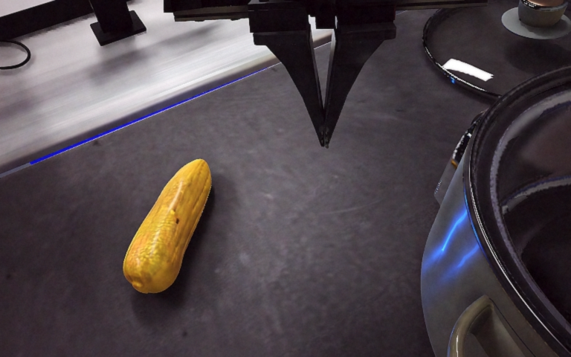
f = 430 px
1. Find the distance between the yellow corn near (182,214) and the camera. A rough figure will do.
0.34 m
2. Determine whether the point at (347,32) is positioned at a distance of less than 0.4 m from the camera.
yes
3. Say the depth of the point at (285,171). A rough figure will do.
0.41 m
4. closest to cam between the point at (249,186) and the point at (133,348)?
the point at (133,348)
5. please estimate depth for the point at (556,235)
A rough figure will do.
0.28 m
